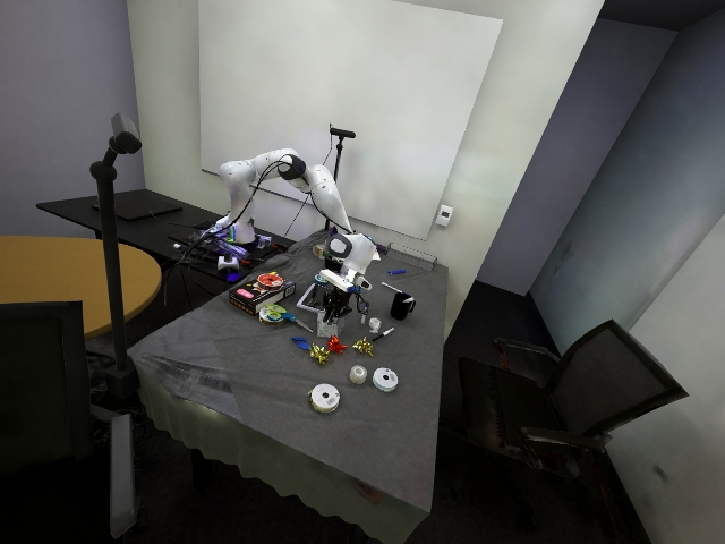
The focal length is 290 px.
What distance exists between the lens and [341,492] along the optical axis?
2.451ft

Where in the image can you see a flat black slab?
(144, 206)

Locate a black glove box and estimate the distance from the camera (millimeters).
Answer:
[242, 295], 1112 millimeters

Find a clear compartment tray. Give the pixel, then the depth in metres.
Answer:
[429,260], 1.958 metres

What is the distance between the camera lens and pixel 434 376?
104.4 cm

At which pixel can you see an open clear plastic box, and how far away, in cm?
(323, 330), 106.8 cm

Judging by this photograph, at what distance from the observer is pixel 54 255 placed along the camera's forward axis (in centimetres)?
112.3

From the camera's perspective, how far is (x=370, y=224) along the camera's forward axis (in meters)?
2.052

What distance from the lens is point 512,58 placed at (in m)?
1.489

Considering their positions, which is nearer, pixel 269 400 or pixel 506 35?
pixel 269 400

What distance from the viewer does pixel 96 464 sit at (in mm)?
812

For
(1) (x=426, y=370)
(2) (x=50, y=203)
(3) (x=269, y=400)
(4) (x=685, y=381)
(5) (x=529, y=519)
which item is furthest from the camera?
(2) (x=50, y=203)

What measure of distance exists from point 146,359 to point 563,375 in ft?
5.714

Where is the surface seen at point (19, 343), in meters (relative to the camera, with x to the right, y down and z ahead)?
(-0.776, 0.163, 0.657)

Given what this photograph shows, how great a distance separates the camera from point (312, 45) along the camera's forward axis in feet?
5.719

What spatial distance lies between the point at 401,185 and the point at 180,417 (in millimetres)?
1636

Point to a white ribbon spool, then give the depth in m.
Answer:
(321, 396), 0.839 m

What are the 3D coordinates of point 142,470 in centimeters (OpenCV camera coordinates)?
(-90.3, 81.5, 118.9)

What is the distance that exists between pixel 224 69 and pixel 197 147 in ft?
1.990

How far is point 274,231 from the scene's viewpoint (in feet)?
7.597

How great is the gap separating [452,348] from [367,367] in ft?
5.246

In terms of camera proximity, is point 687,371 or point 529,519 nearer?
point 529,519

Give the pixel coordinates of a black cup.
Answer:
(401, 314)
